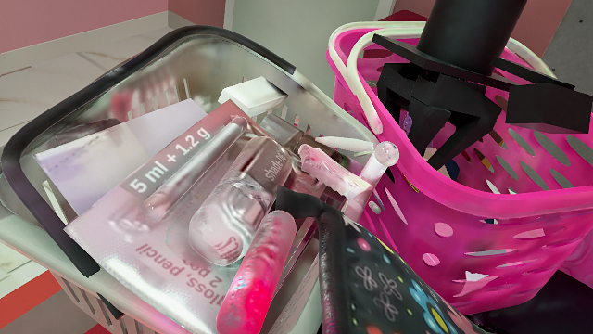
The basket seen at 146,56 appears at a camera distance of 26.8 cm.
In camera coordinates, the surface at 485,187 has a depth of 45.4 cm.
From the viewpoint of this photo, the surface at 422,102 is 33.0 cm away.
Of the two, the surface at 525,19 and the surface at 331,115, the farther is the surface at 525,19.
